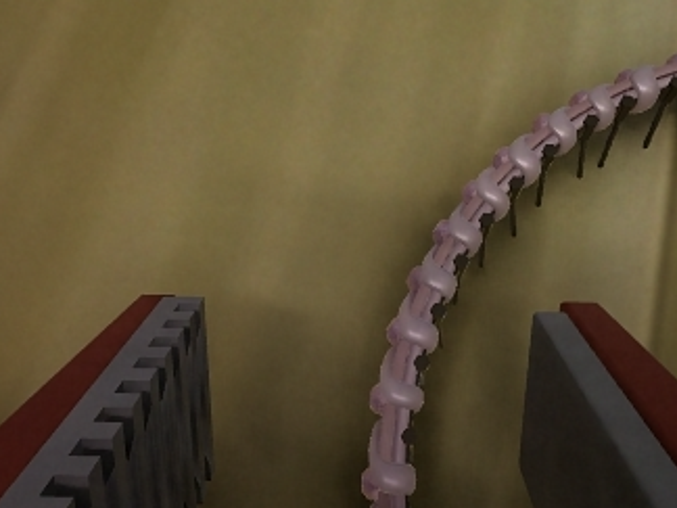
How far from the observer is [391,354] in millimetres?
87

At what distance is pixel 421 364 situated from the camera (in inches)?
3.29

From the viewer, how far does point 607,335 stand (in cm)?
6.1

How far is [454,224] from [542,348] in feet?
0.093

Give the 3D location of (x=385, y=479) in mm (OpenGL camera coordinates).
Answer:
(5, -26, -78)

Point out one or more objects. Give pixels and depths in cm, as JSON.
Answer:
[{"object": "pink beaded headband", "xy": [500, 193], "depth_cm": 9.1}]

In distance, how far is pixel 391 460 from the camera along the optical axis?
81 mm

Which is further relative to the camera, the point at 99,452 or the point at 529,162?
the point at 529,162

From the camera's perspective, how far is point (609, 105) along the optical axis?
9.5 cm

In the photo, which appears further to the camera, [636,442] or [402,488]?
[402,488]

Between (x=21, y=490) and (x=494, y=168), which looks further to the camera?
(x=494, y=168)

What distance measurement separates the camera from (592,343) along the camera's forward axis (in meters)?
0.060

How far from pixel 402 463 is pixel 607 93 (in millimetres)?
58

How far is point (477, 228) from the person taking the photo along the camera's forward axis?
0.295 feet

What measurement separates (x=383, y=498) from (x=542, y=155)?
5.0 cm

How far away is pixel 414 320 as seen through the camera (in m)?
0.085

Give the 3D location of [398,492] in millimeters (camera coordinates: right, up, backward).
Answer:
(7, -27, -78)

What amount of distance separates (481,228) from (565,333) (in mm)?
30
